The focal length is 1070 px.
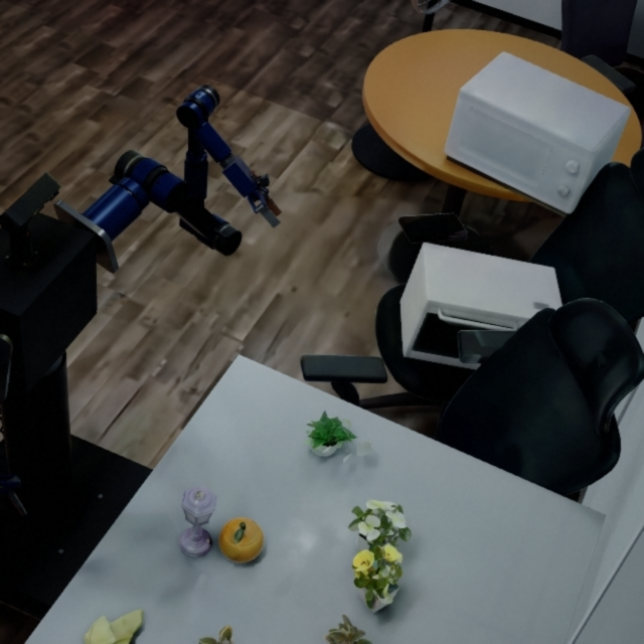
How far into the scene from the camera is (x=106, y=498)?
114.88 inches

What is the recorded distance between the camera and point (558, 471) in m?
2.688

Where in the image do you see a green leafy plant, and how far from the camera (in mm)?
(321, 445), 2611 mm

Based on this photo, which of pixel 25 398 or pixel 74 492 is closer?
pixel 25 398

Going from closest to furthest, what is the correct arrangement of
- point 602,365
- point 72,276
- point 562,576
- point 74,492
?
point 72,276
point 562,576
point 602,365
point 74,492

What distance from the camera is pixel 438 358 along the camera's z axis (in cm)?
329.6

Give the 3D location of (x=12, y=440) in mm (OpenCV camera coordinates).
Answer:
(-740, 283, 2569)

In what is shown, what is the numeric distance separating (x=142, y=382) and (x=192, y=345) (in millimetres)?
252

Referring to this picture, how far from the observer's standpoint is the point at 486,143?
3459 millimetres

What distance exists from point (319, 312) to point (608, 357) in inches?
61.82

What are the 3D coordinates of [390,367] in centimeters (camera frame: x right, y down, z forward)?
(21.1, 14.0, 328.1)

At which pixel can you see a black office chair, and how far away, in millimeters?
(537, 409), 2860 millimeters

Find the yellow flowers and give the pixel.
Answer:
(384, 587)

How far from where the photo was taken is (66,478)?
2.733 metres

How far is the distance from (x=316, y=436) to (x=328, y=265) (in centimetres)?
176.1

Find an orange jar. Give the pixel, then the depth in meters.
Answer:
[234, 553], 2.363 meters

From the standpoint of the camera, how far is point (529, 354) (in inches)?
115.07

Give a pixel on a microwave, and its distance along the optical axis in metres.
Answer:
[507, 144], 3.416 metres

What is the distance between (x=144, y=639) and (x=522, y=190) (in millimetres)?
1943

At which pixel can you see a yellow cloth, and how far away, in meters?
[127, 626], 2.231 meters

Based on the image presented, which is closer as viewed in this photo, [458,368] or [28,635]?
[28,635]

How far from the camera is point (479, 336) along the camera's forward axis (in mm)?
3067

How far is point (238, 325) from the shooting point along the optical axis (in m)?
3.969
